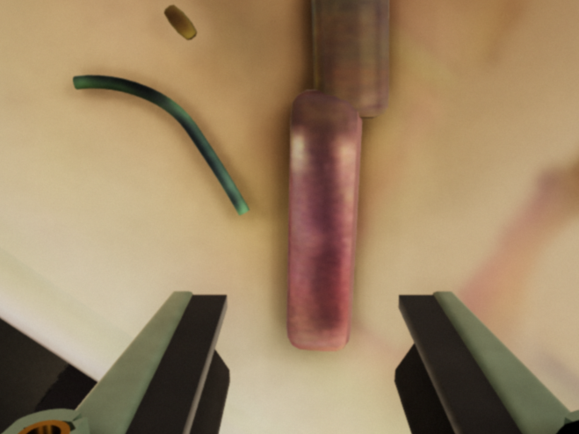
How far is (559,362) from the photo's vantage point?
0.527 feet

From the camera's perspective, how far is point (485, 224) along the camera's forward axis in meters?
0.151

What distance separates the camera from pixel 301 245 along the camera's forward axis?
0.469 ft

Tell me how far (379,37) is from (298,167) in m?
0.037

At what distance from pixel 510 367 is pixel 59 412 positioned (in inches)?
2.61

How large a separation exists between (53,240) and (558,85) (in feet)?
0.472

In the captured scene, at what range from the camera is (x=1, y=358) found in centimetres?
67.3

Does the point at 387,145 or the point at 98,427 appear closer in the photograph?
the point at 98,427

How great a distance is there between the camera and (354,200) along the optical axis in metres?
0.141

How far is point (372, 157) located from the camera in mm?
147

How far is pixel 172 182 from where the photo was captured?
0.489 ft

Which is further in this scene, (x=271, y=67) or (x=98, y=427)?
(x=271, y=67)

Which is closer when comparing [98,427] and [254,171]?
[98,427]

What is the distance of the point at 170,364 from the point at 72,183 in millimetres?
80

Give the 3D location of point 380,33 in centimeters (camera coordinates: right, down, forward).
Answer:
(2.2, -4.4, 13.1)

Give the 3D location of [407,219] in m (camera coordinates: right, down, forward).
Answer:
(0.033, 0.001, 0.151)

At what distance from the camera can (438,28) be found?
0.138 metres
